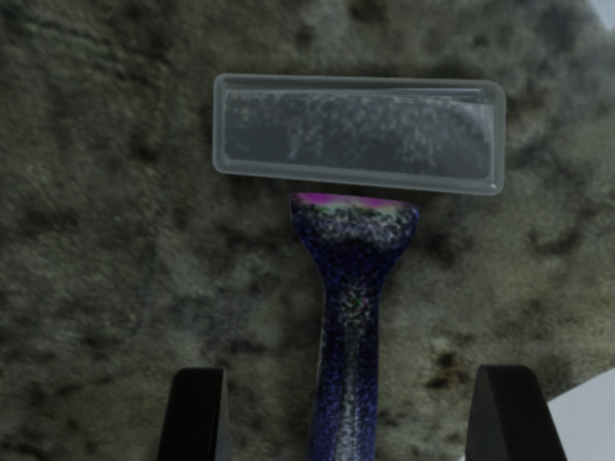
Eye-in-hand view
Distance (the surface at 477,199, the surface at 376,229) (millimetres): 26
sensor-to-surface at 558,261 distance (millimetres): 127
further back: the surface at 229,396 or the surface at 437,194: surface at 229,396
